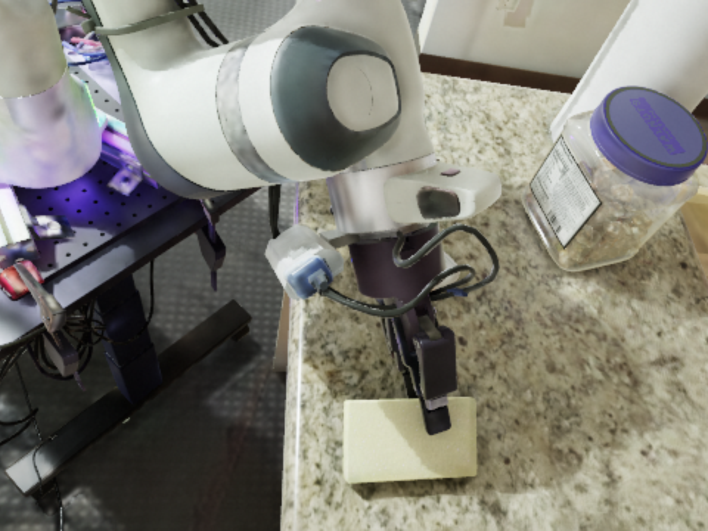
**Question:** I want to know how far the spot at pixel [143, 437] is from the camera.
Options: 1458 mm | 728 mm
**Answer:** 1458 mm

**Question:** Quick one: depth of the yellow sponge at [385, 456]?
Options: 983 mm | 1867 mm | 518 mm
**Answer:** 518 mm

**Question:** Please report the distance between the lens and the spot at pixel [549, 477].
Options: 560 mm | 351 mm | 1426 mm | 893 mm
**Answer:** 560 mm

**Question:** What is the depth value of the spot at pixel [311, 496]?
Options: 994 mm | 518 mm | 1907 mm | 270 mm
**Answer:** 518 mm

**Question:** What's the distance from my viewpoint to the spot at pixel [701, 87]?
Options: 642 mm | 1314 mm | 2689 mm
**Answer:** 642 mm

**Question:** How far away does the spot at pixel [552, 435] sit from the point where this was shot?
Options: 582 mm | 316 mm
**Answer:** 582 mm

